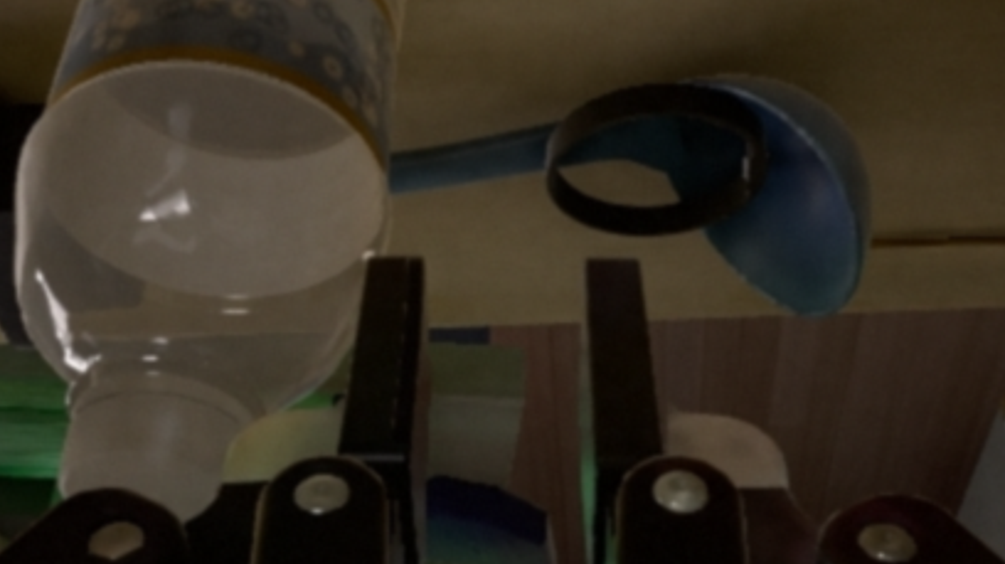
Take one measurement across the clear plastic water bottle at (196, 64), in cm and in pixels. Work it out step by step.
Real size ≈ 5.8 cm
Edge pixels: (64, 53), (394, 81)
Size in pixels = √((394 - 64)² + (81 - 53)²) = 331 px
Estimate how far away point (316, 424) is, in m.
0.14
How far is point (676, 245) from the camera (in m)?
0.48
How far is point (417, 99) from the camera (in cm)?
42.4
